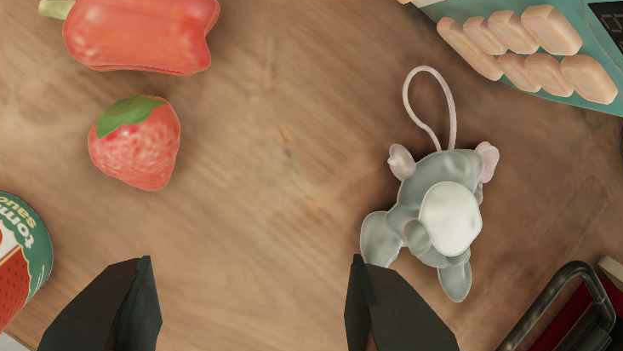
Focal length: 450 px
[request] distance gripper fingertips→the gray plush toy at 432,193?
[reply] The gap between the jaw tips and the gray plush toy at 432,193 is about 100mm.
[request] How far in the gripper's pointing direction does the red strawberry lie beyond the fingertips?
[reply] The forward offset of the red strawberry from the gripper's fingertips along the gripper's pointing direction is 64mm.
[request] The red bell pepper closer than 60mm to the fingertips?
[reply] no
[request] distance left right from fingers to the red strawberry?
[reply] The lateral shift required before the jaws line up with the red strawberry is 47mm to the left.
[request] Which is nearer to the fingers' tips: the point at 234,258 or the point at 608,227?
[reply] Of the point at 234,258 and the point at 608,227, the one with less distance to the fingertips is the point at 234,258.
